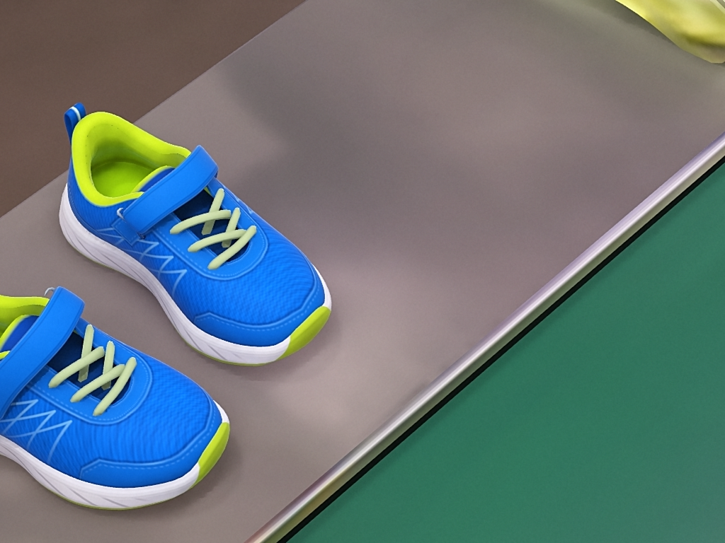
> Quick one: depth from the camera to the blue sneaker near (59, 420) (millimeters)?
962
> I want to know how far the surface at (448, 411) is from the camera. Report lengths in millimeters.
1051
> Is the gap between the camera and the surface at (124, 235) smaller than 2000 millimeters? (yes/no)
yes
